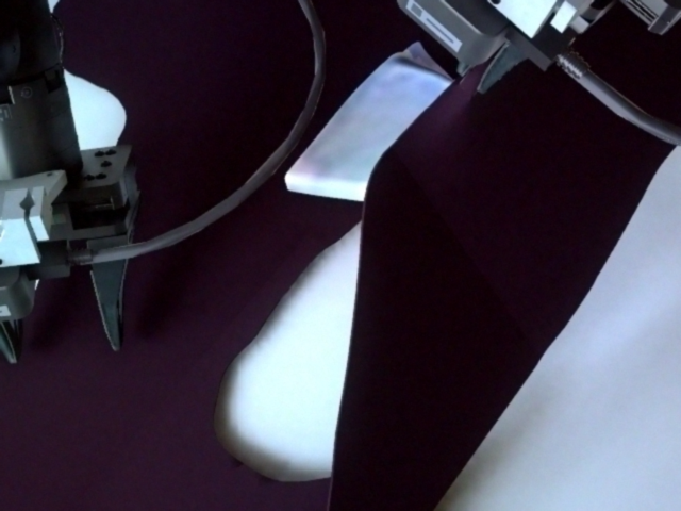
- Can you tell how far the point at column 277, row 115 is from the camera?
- Its depth is about 0.803 m.
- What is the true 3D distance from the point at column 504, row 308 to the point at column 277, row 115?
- Looks like 0.216 m.
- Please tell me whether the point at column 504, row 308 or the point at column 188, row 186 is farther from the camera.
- It would be the point at column 188, row 186.
